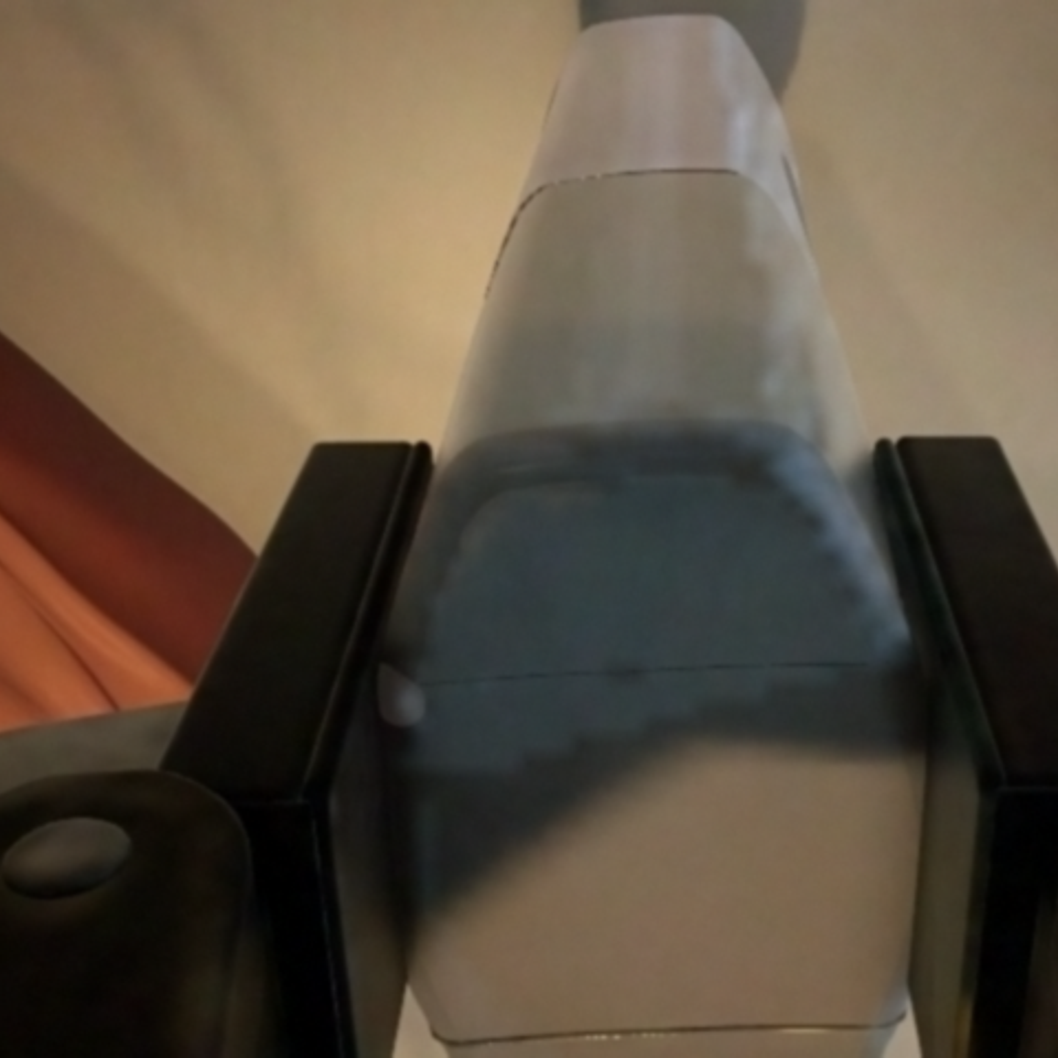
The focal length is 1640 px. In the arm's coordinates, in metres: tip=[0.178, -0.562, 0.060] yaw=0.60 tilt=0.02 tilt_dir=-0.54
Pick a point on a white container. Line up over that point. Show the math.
White container: at (618, 87)
Spot straight below the gripper: (643, 179)
Offset right in the image ≈ -0.002 m
Offset up in the image ≈ 0.020 m
Image right, in the arm's axes = (cos(yaw), sin(yaw)) = (cos(0.60), sin(0.60)) = (0.825, 0.565)
Image up, in the arm's axes = (-sin(yaw), cos(yaw)) = (-0.565, 0.825)
Move = offset right × image right + offset up × image up = -0.002 × (0.825, 0.565) + 0.020 × (-0.565, 0.825) = (-0.013, 0.015) m
Goal = tip + move = (0.178, -0.562) + (-0.013, 0.015) = (0.165, -0.547) m
Length of the move = √((-0.013)² + 0.015²) = 0.01985 m
Lined up before moving (within 0.02 m)? 0.01985 < 0.02, so yes
